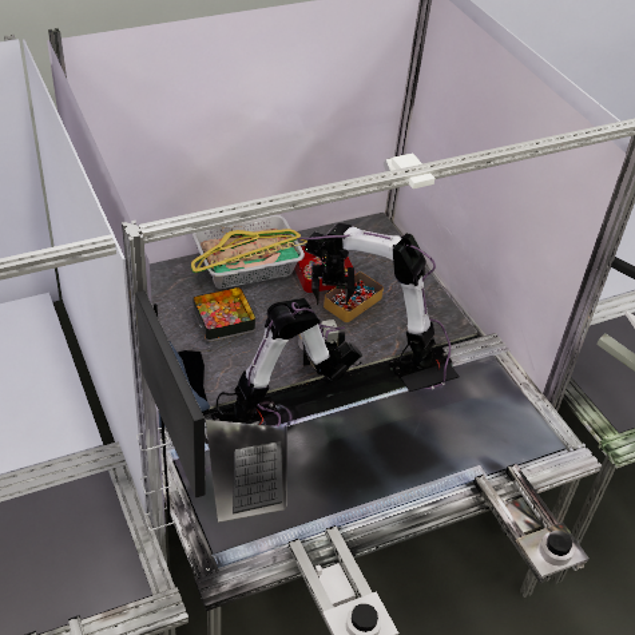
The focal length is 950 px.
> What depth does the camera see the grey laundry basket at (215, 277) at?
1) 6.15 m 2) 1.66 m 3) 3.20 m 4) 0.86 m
3
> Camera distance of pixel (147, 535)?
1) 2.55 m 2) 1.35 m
1
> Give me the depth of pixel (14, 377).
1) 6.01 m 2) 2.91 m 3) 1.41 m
2
